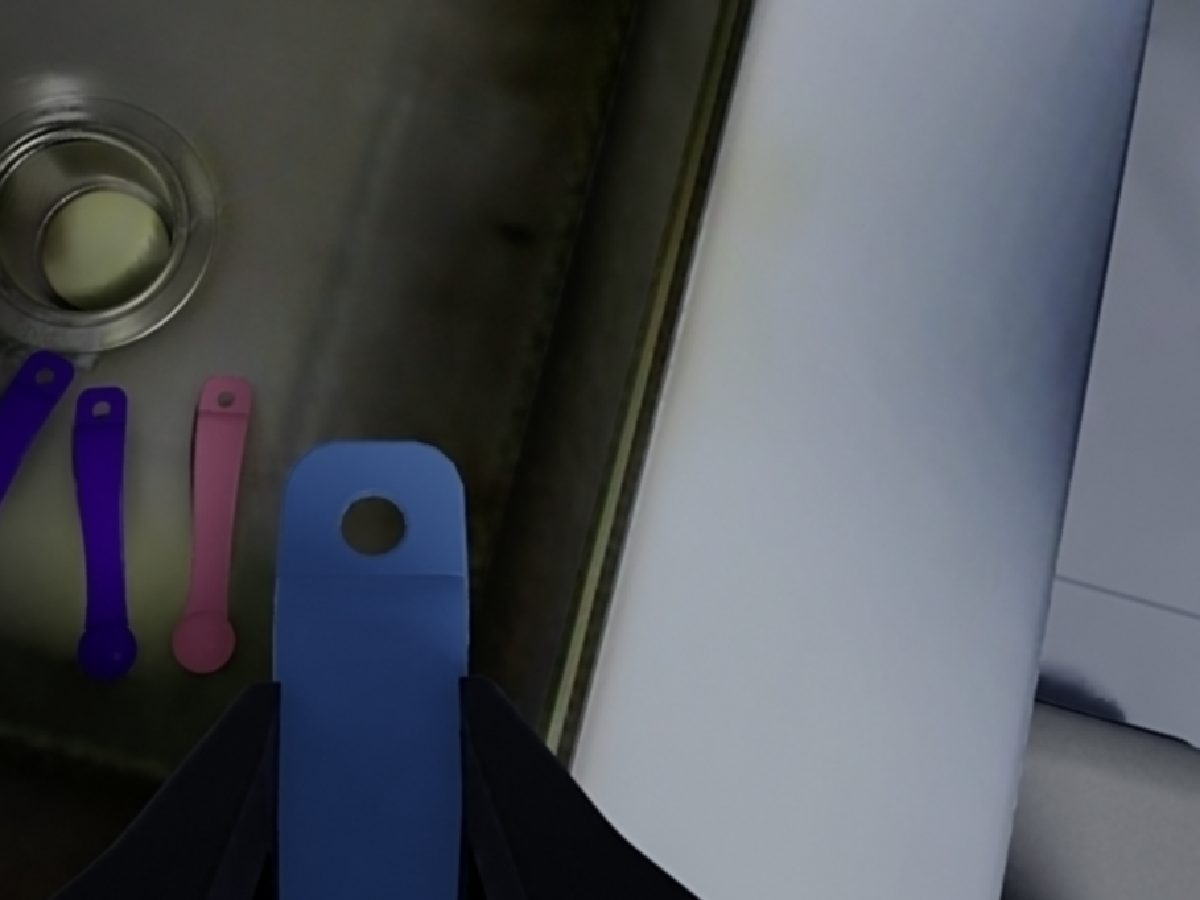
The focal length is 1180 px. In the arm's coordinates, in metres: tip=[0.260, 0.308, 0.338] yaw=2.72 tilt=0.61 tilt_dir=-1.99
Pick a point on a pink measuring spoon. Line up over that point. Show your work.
Pink measuring spoon: at (214, 466)
Where the gripper would land: (381, 618)
Offset right in the image ≈ -0.060 m
Offset up in the image ≈ 0.055 m
Image right, in the arm's axes = (cos(yaw), sin(yaw)) = (cos(2.72), sin(2.72)) = (-0.912, 0.409)
Image up, in the arm's axes = (-sin(yaw), cos(yaw)) = (-0.409, -0.912)
Move = offset right · image right + offset up · image up = -0.060 · (-0.912, 0.409) + 0.055 · (-0.409, -0.912) = (0.032, -0.075) m
Target = tip + move = (0.260, 0.308) + (0.032, -0.075) = (0.292, 0.233) m
Distance to move = √(0.032² + (-0.075)²) = 0.082 m
Lined up before the move (within 0.02 m)? 0.082 ≥ 0.02, so no
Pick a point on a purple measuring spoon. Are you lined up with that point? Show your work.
Purple measuring spoon: at (99, 528)
Where the gripper would land: (381, 618)
Offset right in the image ≈ -0.101 m
Offset up in the image ≈ 0.034 m
Image right, in the arm's axes = (cos(yaw), sin(yaw)) = (cos(2.72), sin(2.72)) = (-0.912, 0.409)
Image up, in the arm's axes = (-sin(yaw), cos(yaw)) = (-0.409, -0.912)
Move = offset right · image right + offset up · image up = -0.101 · (-0.912, 0.409) + 0.034 · (-0.409, -0.912) = (0.078, -0.072) m
Target = tip + move = (0.260, 0.308) + (0.078, -0.072) = (0.338, 0.236) m
Distance to move = √(0.078² + (-0.072)²) = 0.106 m
Lined up (within 0.02 m)? 0.106 ≥ 0.02, so no
